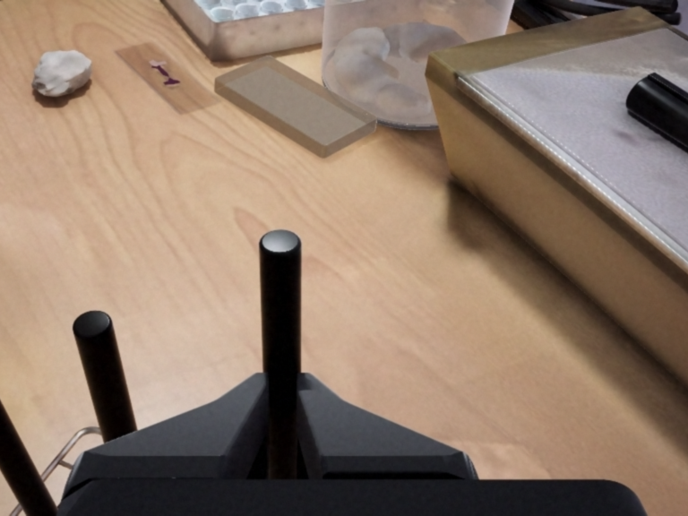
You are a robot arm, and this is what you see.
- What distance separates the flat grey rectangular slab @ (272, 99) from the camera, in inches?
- approximately 21.5 in
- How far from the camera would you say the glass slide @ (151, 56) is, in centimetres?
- approximately 58.3 cm
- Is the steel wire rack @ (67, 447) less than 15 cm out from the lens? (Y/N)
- N
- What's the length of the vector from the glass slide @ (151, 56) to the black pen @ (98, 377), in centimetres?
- approximately 41.1 cm
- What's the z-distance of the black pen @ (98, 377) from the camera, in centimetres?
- approximately 20.1 cm
